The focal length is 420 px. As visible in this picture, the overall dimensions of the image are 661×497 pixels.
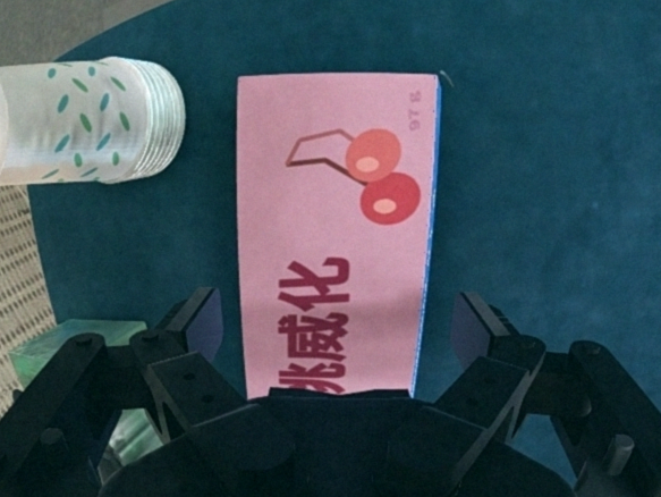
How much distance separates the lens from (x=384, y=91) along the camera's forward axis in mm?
149

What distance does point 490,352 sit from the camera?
112 millimetres

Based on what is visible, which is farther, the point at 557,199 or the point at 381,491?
the point at 557,199

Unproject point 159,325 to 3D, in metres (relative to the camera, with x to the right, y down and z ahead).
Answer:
(-0.053, 0.024, 0.122)

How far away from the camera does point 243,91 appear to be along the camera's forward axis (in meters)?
0.17

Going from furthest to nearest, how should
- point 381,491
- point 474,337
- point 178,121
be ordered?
point 178,121 → point 474,337 → point 381,491

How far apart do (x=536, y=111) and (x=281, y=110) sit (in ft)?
0.39

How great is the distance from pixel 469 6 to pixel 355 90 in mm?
81

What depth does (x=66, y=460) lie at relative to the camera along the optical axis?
64 millimetres

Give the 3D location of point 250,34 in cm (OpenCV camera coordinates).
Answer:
(-4.4, -11.5, 20.3)

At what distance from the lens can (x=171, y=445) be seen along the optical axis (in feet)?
0.22

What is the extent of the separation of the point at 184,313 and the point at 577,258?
181 mm

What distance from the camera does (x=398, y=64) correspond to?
7.34 inches

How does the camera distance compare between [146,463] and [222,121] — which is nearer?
[146,463]

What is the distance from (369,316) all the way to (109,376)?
0.355 ft

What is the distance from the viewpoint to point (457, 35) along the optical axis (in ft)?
0.57

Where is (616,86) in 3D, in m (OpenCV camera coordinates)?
(0.137, -0.076, 0.158)

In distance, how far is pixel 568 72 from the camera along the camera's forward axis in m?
0.16

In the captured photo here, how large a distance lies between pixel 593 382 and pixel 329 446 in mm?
64

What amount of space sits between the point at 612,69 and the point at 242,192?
0.18 metres

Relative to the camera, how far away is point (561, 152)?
17.5cm

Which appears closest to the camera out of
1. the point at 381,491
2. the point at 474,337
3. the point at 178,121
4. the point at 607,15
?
the point at 381,491

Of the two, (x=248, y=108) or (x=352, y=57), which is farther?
(x=352, y=57)
